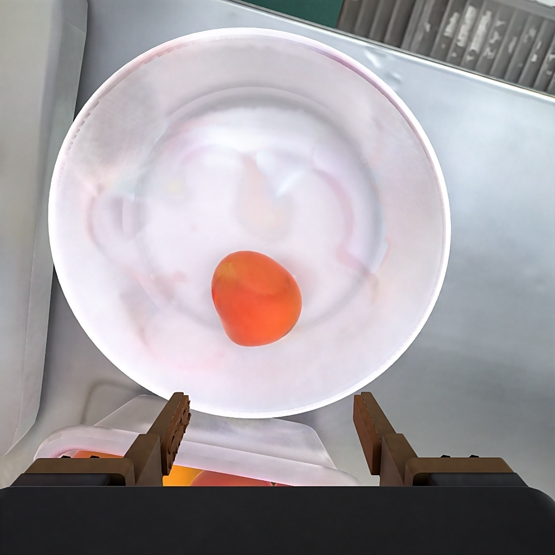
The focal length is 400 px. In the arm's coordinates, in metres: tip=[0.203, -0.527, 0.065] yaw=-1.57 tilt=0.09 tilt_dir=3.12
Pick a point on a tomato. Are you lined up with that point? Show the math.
Tomato: at (245, 292)
Going straight down, the gripper lands at: (274, 338)
Offset right in the picture ≈ -0.016 m
Offset up in the picture ≈ 0.033 m
Picture right, in the arm's axes = (cos(yaw), sin(yaw)) = (cos(-1.57), sin(-1.57)) = (0.001, -1.000)
Picture up, in the arm's axes = (-sin(yaw), cos(yaw)) = (1.000, 0.001)
Move = offset right · picture right + offset up · picture up = -0.016 · (0.001, -1.000) + 0.033 · (1.000, 0.001) = (0.033, 0.016) m
Goal = tip + move = (0.203, -0.527) + (0.033, 0.016) = (0.236, -0.511) m
Length of the move = √(0.033² + 0.016²) = 0.037 m
Lined up (within 0.02 m)? 0.037 ≥ 0.02, so no
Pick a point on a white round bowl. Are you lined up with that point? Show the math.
White round bowl: at (124, 179)
Going straight down, the gripper lands at: (274, 338)
Offset right in the picture ≈ -0.087 m
Offset up in the picture ≈ 0.089 m
Picture right, in the arm's axes = (cos(yaw), sin(yaw)) = (cos(-1.57), sin(-1.57)) = (0.001, -1.000)
Picture up, in the arm's axes = (-sin(yaw), cos(yaw)) = (1.000, 0.001)
Move = offset right · picture right + offset up · picture up = -0.087 · (0.001, -1.000) + 0.089 · (1.000, 0.001) = (0.089, 0.087) m
Goal = tip + move = (0.203, -0.527) + (0.089, 0.087) = (0.292, -0.440) m
Length of the move = √(0.089² + 0.087²) = 0.124 m
Lined up (within 0.02 m)? 0.124 ≥ 0.02, so no
